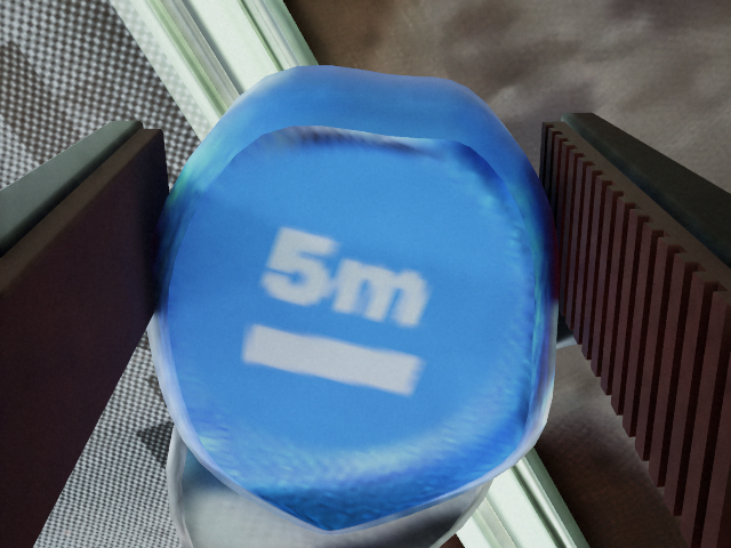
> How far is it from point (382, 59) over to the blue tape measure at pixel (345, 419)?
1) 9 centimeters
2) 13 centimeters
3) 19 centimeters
3) 19 centimeters
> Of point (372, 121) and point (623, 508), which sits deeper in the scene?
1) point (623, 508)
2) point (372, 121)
1) point (623, 508)
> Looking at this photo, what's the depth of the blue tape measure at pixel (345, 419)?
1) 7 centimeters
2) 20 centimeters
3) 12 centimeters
3) 12 centimeters
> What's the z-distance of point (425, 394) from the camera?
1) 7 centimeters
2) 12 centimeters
2) 12 centimeters
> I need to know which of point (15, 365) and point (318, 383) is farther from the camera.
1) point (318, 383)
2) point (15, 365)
1) point (318, 383)
